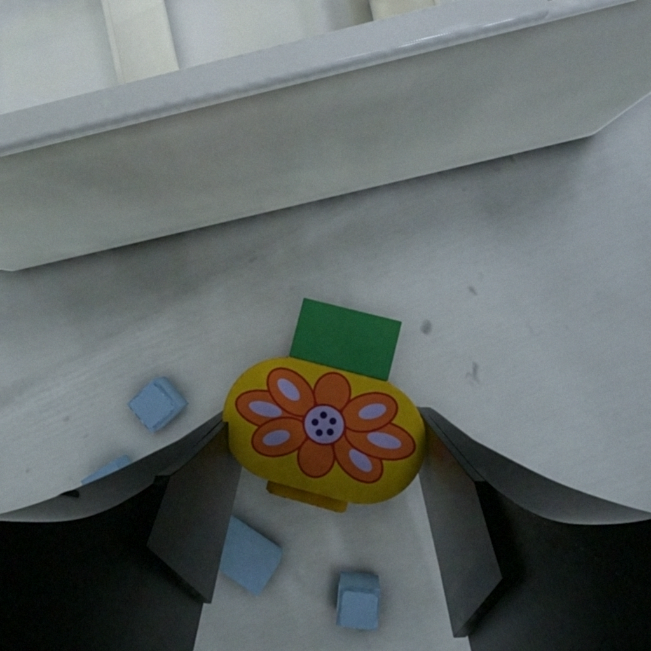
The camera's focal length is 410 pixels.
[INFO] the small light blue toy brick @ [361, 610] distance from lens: 158 millimeters
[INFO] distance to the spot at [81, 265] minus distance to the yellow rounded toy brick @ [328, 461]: 54 millimeters
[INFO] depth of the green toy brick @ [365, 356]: 127 millimeters
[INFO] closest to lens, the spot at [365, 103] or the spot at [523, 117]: the spot at [365, 103]
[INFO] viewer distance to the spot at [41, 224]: 134 millimeters
